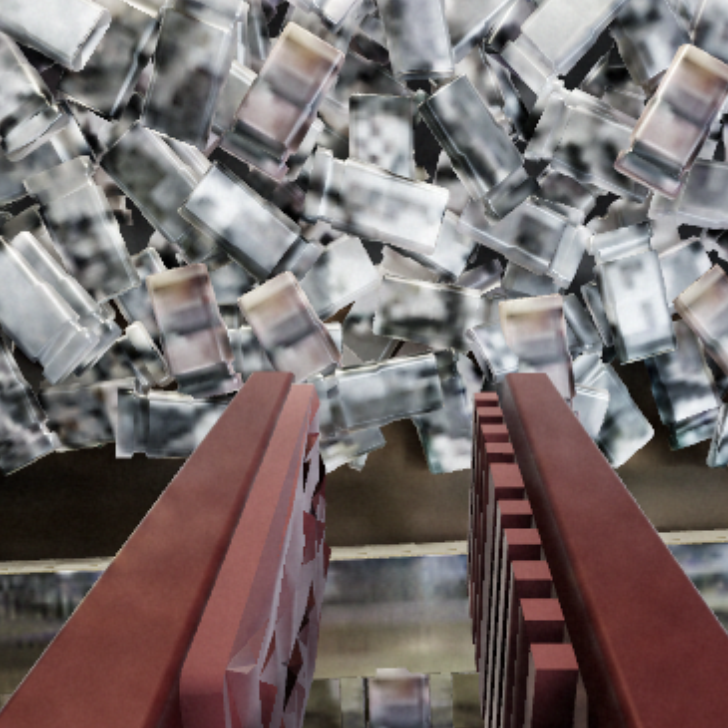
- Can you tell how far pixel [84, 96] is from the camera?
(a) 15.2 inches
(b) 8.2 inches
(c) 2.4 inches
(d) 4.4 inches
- d
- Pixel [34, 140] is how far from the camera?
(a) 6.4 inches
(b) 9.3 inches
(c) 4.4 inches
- c
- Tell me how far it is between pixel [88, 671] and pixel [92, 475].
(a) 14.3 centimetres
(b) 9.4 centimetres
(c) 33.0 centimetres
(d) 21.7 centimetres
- b
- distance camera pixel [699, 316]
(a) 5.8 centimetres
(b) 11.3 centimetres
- b
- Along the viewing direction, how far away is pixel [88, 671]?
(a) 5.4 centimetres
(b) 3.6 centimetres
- b
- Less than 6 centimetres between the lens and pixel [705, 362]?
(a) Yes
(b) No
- b
